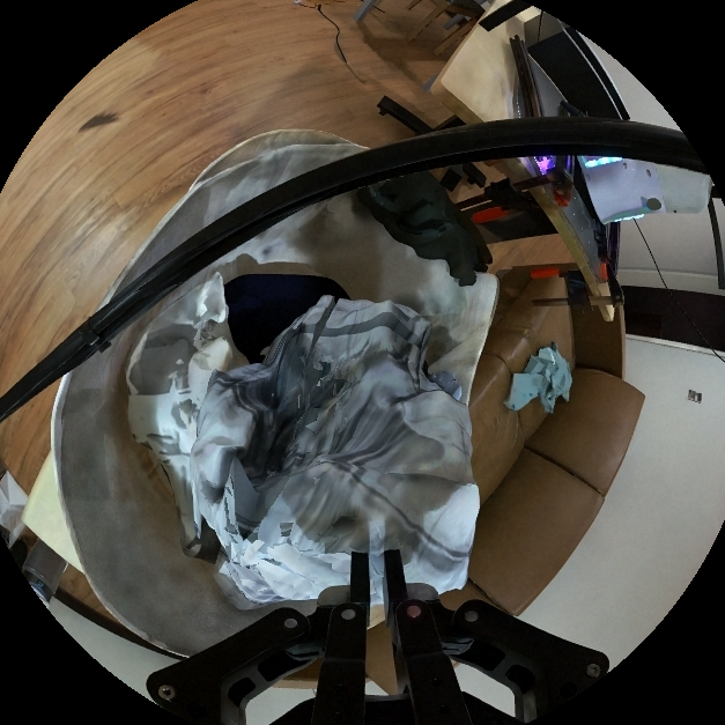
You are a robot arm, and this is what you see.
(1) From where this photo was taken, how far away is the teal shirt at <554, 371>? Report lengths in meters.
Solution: 0.806 m
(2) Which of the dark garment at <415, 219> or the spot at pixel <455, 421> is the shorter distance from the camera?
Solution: the spot at pixel <455, 421>
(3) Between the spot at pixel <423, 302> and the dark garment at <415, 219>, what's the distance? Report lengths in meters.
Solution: 0.107 m
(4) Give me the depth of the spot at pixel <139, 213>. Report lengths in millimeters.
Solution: 613 mm
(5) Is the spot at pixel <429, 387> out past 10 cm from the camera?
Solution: yep
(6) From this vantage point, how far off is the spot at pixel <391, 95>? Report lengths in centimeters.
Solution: 89.4 cm
